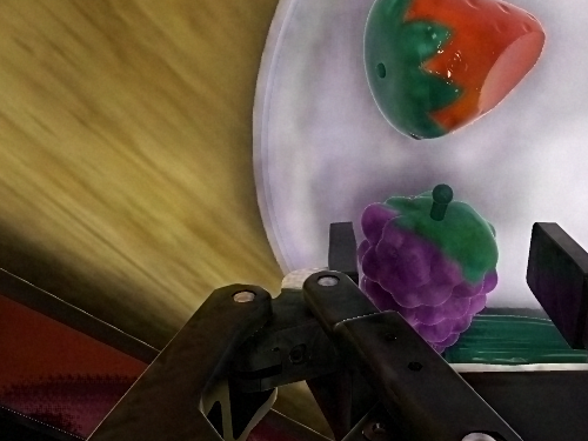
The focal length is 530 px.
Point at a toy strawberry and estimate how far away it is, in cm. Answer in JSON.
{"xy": [456, 65], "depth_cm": 13.2}
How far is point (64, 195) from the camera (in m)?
0.203
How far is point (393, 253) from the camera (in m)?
0.168
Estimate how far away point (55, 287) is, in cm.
22.6
